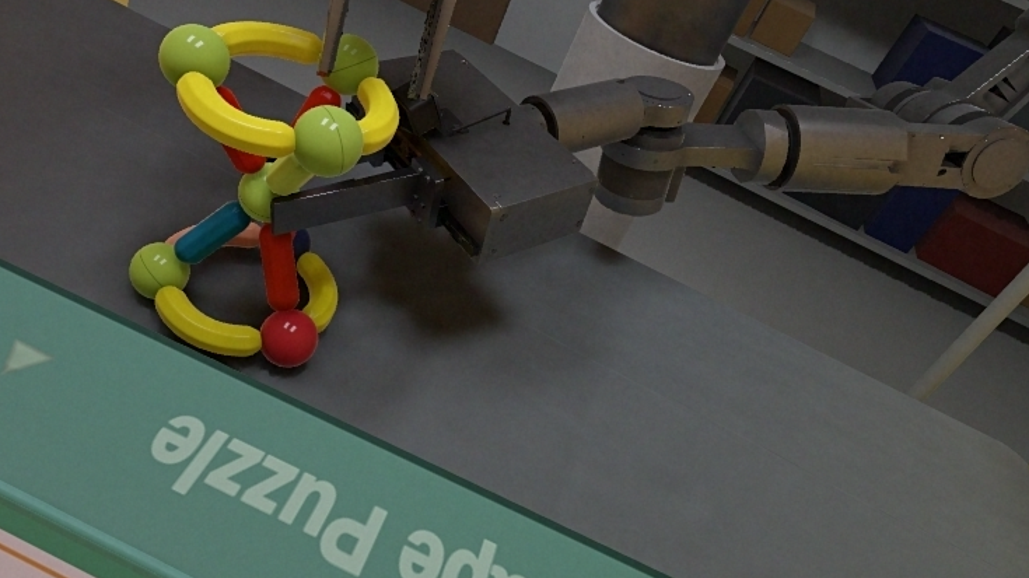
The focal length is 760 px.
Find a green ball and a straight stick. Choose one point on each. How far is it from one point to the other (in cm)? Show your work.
Green ball: at (167, 270), depth ≈ 44.1 cm
Straight stick: at (283, 297), depth ≈ 43.4 cm
Gap in the image plane ≈ 7.1 cm
Depth gap = 44.1 - 43.4 = 0.7 cm
Straight-line distance = sqrt(gap in the image plane^2 + depth gap^2) = sqrt(7.1^2 + 0.7^2) = 7.1 cm
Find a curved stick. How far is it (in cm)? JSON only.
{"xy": [325, 305], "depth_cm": 46.8}
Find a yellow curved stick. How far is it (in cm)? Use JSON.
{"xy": [378, 119], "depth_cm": 38.3}
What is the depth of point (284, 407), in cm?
19.2
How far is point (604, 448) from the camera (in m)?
0.483
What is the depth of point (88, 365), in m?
0.184
